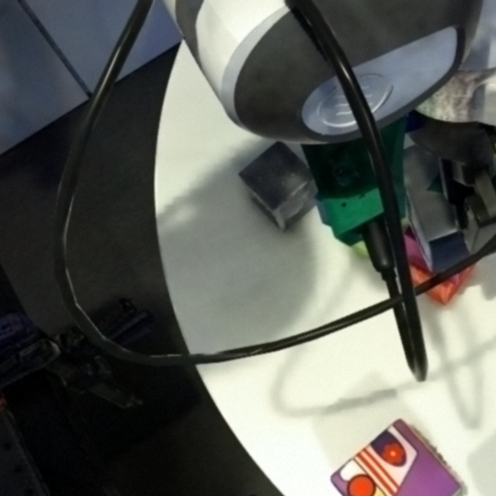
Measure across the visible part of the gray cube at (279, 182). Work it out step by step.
Actual size: about 7.6 cm
Edges: (257, 157), (306, 214)
Apparent size = sqrt((306 - 257)^2 + (214 - 157)^2) = 75 px
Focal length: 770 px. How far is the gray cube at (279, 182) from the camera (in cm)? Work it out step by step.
Distance from the camera = focal length * actual size / apparent size = 770 * 7.6 / 75 = 78.0 cm
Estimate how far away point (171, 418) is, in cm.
150.3
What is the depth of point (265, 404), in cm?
72.3
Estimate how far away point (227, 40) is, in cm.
28.7
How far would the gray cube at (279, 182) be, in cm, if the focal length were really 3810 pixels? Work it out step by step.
Distance from the camera = focal length * actual size / apparent size = 3810 * 7.6 / 75 = 386.1 cm
